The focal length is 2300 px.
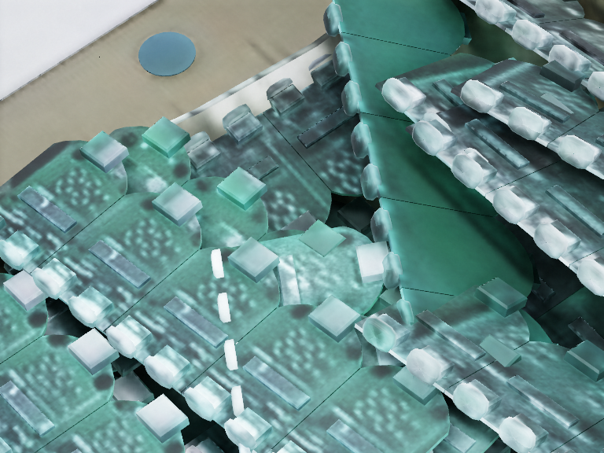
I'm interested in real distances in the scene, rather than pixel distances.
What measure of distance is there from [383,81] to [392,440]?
0.097m

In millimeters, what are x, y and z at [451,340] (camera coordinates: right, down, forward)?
(33, 26, 516)

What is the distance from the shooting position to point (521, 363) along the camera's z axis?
516 mm

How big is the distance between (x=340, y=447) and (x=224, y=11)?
0.223m

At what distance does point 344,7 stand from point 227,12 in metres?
0.114

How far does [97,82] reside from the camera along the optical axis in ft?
2.223

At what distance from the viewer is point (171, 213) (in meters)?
0.548

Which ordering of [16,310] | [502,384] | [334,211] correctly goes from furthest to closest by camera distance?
[334,211] → [16,310] → [502,384]

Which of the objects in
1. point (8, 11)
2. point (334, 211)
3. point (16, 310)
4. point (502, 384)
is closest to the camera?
point (502, 384)

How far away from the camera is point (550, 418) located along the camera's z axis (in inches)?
19.78

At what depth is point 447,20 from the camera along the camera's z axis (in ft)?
1.962

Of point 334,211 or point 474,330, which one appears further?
point 334,211

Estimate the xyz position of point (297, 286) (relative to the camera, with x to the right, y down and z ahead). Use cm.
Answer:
(-0.1, 1.4, 53.5)

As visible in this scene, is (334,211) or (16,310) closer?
(16,310)

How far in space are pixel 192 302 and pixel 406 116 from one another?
0.247 ft

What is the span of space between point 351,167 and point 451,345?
84 mm

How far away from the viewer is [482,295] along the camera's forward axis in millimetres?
532

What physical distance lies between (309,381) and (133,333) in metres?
0.044

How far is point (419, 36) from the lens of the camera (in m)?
0.589

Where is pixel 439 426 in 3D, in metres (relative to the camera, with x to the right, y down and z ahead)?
(0.030, 0.044, 0.502)

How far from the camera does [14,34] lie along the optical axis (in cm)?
68.8

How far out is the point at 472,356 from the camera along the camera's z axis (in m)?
0.513
